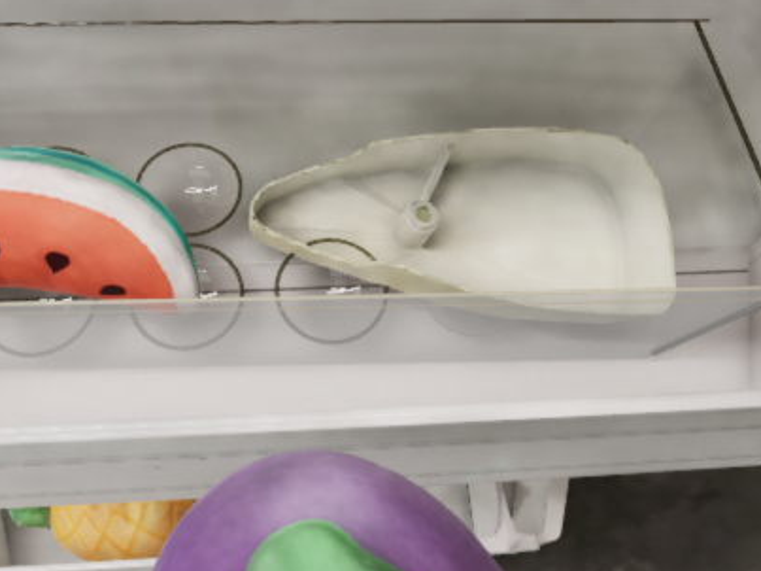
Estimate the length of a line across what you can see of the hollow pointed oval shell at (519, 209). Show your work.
Real span ≈ 15.2 cm
Endpoints: (249, 215), (666, 206)
Apparent span = √((666 - 249)² + (215 - 206)²) = 417 px
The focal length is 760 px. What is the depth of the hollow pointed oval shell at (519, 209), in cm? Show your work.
Depth = focal length × real span / apparent span = 760 × 15.2 / 417 = 27.7 cm
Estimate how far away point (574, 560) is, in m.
1.38
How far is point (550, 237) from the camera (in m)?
0.29
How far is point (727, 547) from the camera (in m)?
1.40
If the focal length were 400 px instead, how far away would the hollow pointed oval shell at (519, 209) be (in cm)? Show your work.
Depth = focal length × real span / apparent span = 400 × 15.2 / 417 = 14.6 cm
